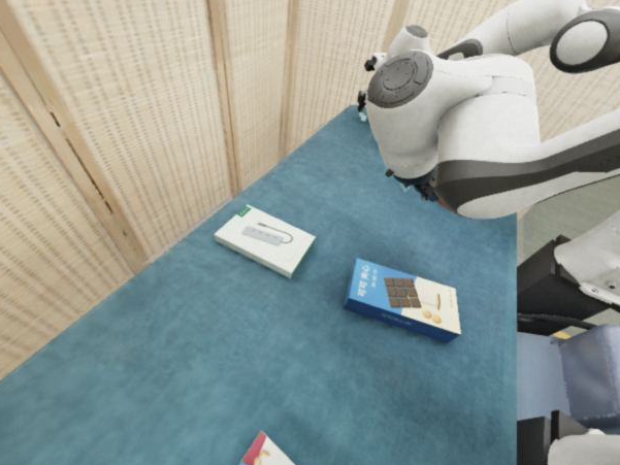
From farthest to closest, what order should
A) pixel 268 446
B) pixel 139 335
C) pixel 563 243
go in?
pixel 563 243 → pixel 139 335 → pixel 268 446

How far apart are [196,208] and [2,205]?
567 millimetres

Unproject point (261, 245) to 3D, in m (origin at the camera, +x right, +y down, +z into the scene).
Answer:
(-0.103, 0.025, 0.585)

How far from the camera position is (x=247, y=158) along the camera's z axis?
1236 millimetres

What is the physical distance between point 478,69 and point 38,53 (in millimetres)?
769

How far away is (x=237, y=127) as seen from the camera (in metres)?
1.059

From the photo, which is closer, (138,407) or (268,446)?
(268,446)

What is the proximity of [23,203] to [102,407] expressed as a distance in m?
0.531

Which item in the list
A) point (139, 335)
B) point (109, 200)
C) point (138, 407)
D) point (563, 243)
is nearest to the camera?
point (138, 407)

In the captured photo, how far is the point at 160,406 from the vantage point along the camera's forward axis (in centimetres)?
41.8

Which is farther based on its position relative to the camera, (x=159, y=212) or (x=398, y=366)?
(x=159, y=212)

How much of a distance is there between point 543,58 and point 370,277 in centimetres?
127.1

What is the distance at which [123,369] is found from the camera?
44.1 cm

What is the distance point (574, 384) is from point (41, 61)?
1.281m

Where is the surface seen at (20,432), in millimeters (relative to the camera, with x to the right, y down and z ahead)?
(-380, 260, 386)

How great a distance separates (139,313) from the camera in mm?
494

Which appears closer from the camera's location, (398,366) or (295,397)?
(295,397)

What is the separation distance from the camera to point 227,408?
1.393 feet

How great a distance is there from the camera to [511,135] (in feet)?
0.781

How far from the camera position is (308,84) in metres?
1.293

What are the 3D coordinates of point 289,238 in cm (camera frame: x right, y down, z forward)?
(-4.4, 1.0, 60.6)

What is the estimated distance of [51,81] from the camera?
547 millimetres

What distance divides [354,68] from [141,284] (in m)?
1.254
